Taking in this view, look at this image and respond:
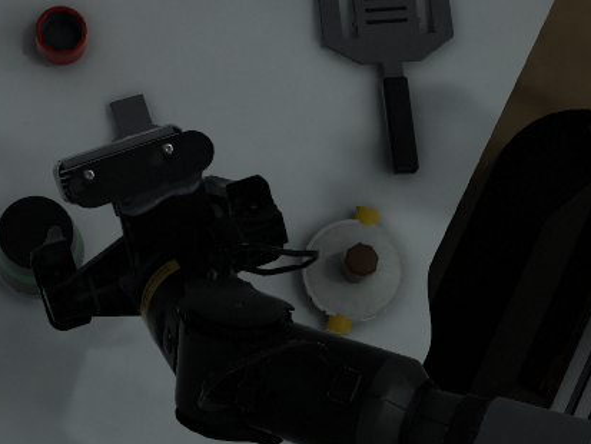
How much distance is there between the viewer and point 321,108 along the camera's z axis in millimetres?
1113

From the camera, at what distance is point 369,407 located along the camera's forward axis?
2.348ft

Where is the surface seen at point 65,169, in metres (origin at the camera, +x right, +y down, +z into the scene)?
(-0.123, -0.028, 0.832)

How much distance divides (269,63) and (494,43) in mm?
164

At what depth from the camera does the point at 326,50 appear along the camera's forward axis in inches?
44.23

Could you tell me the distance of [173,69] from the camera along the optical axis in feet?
3.628

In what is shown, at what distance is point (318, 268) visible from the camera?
106.7cm

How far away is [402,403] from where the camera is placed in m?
0.719

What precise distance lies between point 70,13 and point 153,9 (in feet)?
0.210

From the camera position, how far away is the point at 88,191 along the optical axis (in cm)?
83.1

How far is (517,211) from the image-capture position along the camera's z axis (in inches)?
65.53

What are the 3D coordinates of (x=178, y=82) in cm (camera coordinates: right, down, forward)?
(-8.3, -9.8, 110.4)
